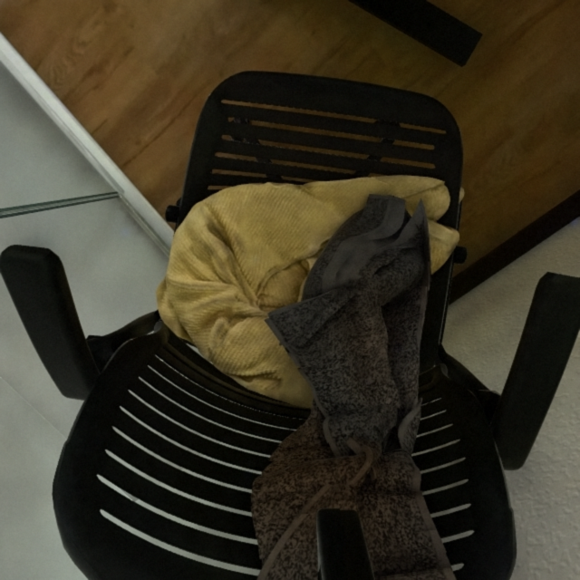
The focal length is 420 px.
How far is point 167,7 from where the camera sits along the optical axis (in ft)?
3.351

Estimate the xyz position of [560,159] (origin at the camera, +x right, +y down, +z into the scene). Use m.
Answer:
(0.686, -0.330, 1.074)

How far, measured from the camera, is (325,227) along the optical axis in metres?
0.628

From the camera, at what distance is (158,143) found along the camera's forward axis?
3.651 ft

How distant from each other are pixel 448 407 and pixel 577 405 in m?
0.214

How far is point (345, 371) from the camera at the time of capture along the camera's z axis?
494 mm

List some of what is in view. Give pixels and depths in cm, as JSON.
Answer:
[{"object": "black chair", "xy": [106, 356], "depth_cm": 55.4}]

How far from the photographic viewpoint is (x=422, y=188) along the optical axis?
0.628m

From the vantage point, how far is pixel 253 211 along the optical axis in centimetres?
61.5

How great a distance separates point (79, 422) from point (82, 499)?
77 mm

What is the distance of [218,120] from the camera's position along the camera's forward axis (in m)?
0.625

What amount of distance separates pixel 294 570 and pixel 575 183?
115.2 cm

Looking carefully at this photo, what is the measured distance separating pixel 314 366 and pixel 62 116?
101.9 centimetres

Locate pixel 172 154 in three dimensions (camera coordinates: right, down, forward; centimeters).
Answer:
(-31.0, -35.8, 111.9)

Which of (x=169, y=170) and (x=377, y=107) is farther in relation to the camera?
(x=169, y=170)

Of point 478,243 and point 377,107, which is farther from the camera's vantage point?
point 478,243

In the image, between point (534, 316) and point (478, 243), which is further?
point (478, 243)

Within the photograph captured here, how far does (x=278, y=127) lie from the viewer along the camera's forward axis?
1.086 metres
